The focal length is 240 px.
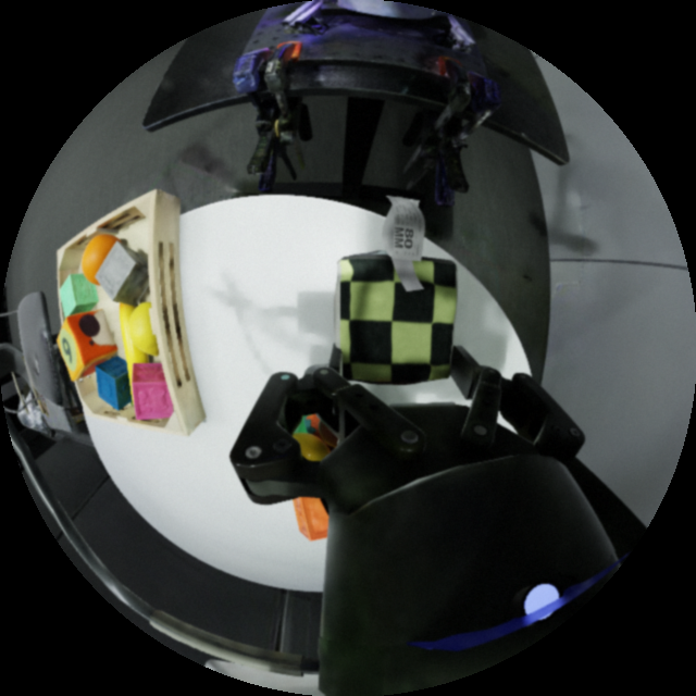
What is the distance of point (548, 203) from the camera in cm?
80.5

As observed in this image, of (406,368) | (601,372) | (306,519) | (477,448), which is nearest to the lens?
(477,448)

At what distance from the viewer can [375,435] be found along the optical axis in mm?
78

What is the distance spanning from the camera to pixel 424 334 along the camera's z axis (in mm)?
140

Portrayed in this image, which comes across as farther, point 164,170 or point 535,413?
point 164,170

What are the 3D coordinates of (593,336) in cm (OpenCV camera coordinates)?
(115.0, -5.4, 70.9)

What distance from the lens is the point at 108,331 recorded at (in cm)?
24.1

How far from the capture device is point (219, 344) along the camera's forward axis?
0.878ft

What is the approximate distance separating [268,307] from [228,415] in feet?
0.531

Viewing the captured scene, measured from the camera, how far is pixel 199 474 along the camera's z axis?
329 millimetres

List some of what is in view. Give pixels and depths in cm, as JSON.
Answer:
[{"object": "yellow lemon", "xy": [141, 336], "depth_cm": 20.4}, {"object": "pink block", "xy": [150, 374], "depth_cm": 22.8}, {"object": "orange cube toy", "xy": [79, 337], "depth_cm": 18.3}, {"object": "grey block", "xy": [129, 269], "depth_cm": 18.3}]

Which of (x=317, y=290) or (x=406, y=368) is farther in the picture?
(x=317, y=290)

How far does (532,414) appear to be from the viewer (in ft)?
0.304

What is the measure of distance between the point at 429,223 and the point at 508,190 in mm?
534

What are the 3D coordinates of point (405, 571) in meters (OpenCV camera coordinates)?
(0.009, 0.035, 0.026)

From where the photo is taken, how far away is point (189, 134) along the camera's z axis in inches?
28.00

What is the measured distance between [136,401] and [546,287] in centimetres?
159.8

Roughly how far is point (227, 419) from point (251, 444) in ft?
0.889
